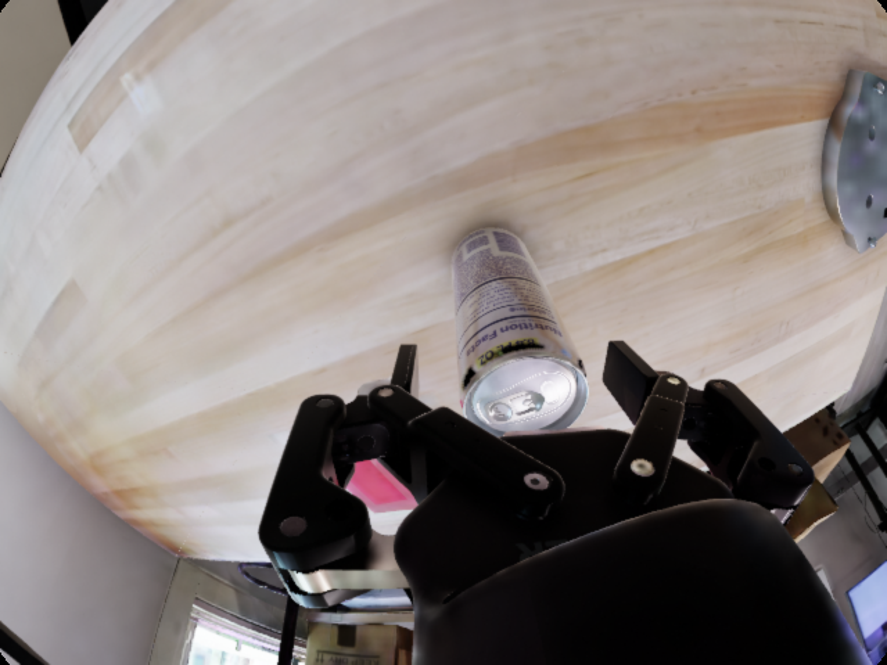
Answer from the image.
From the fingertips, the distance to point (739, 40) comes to 28 centimetres.
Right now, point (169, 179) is 26 centimetres from the gripper tips.
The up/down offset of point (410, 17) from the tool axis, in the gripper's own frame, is 18 centimetres up.
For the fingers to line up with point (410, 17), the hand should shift 5 centimetres left.
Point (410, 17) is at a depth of 16 centimetres.
